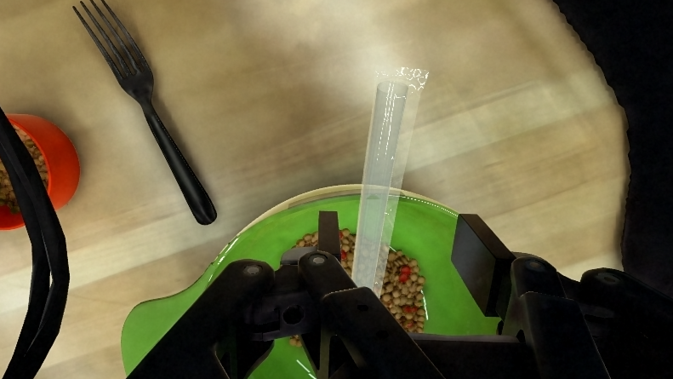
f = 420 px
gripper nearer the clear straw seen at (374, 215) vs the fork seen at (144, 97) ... The clear straw.
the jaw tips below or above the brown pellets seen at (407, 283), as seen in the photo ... Above.
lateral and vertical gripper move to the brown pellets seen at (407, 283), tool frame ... It's 3 centimetres right and 9 centimetres down.
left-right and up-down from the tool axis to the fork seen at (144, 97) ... Shift 14 centimetres left and 4 centimetres up.
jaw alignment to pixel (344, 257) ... 1 centimetre left and 7 centimetres down.
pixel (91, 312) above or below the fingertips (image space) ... Below.
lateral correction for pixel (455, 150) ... 7 centimetres right.
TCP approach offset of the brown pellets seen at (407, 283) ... 10 centimetres.
